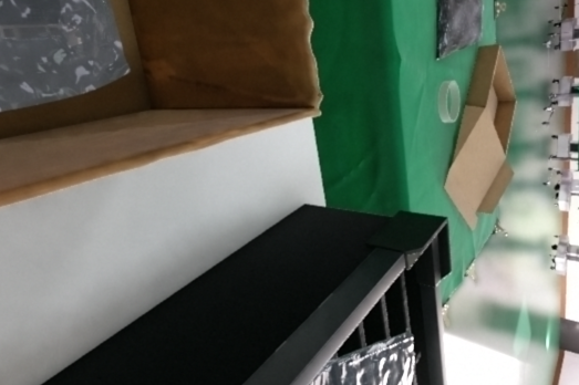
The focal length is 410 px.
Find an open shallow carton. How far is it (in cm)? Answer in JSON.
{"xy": [474, 151], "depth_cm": 95.9}
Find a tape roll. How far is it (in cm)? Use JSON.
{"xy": [441, 95], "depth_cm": 83.3}
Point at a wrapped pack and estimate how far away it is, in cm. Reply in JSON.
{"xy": [450, 24], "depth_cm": 83.3}
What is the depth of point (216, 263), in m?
0.376
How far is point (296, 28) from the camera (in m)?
0.202
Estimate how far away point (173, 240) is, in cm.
33.9
